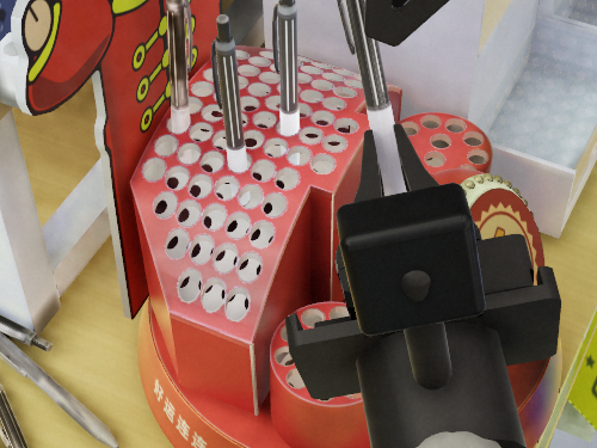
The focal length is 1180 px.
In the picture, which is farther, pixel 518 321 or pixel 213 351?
pixel 213 351

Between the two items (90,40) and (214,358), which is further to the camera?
(214,358)

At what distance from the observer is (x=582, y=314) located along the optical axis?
2.632 feet

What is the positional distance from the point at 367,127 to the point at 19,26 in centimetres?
23.3

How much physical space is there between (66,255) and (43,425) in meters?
0.114

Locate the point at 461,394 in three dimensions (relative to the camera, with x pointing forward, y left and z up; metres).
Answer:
(0.426, -0.059, -0.061)

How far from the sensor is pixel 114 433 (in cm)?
73.9

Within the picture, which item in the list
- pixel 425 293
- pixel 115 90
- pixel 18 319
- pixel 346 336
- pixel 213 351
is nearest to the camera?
pixel 425 293

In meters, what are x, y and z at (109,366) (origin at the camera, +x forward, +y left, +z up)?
(0.772, 0.125, -0.094)

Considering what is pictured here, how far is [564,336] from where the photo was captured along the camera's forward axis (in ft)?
2.593

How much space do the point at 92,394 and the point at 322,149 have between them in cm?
23.3

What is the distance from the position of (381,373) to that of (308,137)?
29.3 centimetres

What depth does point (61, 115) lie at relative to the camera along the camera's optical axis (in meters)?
0.925

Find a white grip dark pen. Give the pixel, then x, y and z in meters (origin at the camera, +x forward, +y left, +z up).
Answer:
[285, 81], at (0.637, 0.007, 0.077)

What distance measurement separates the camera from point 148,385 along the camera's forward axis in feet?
2.450

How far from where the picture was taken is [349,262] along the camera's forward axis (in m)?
0.371

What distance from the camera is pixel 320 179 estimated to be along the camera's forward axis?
0.647 metres

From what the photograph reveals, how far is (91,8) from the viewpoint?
1.838ft
